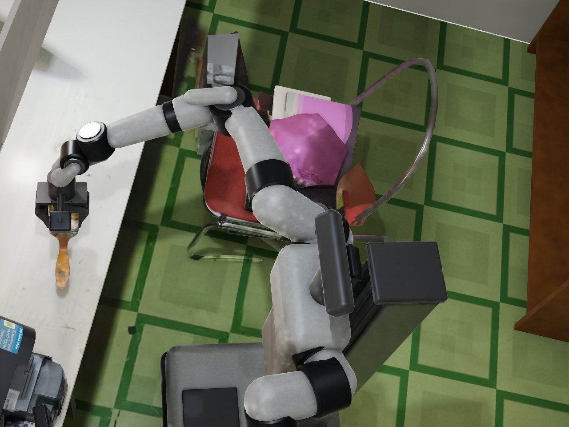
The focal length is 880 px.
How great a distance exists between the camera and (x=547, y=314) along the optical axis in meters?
2.728

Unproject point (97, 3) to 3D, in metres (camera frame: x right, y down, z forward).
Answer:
(-0.489, -0.548, 2.298)

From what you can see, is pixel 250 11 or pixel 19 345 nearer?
pixel 19 345

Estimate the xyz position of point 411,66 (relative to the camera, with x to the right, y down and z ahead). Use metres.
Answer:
(0.477, -0.550, 3.299)

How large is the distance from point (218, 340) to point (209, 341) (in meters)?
0.026

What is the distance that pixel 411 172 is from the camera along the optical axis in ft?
7.274

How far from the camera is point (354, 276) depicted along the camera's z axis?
4.649 ft

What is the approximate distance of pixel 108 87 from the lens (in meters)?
2.186

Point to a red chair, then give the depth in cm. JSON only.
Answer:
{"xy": [217, 167], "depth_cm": 246.9}

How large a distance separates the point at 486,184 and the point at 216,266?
40.27 inches

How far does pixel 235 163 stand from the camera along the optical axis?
2487mm

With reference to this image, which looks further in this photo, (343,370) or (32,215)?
(32,215)

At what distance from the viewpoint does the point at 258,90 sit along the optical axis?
311.9 cm

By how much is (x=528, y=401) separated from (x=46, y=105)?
67.44 inches

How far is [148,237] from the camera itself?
9.131ft

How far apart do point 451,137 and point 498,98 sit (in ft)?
0.920

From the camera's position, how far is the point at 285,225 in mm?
1549
